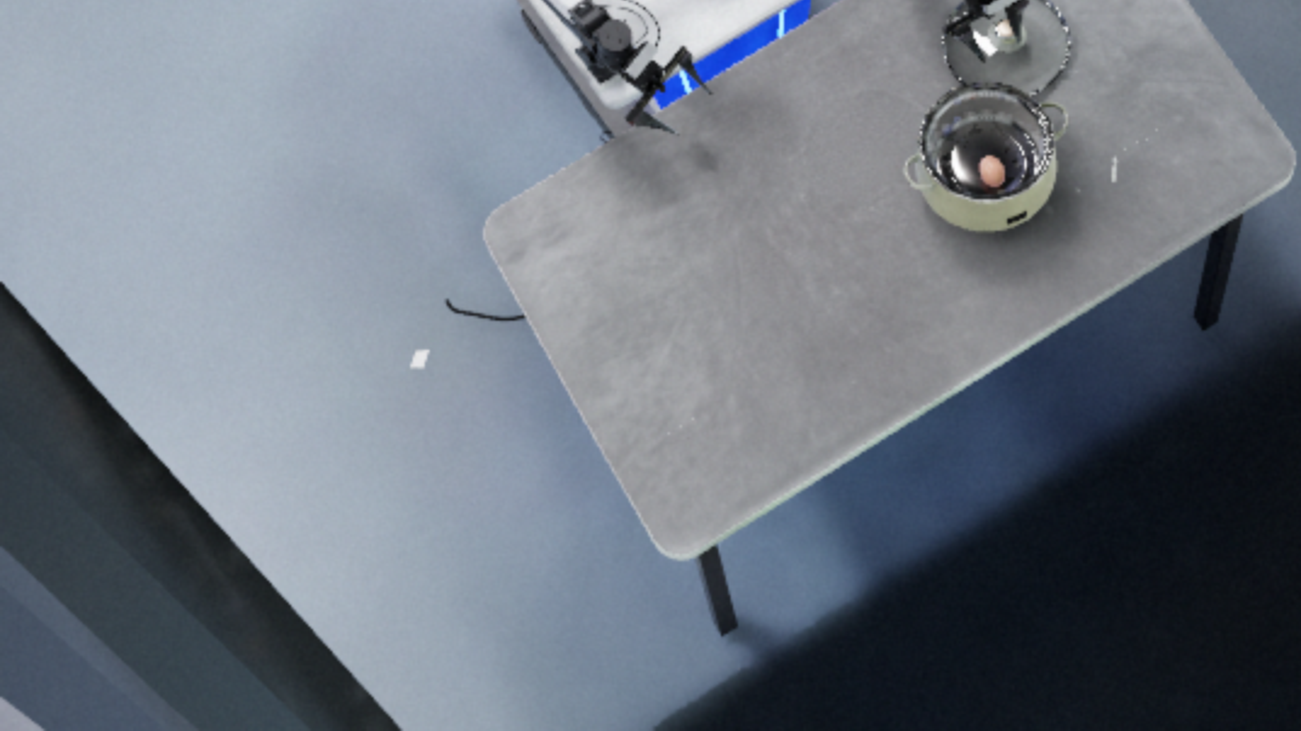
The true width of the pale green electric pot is 0.25 m.
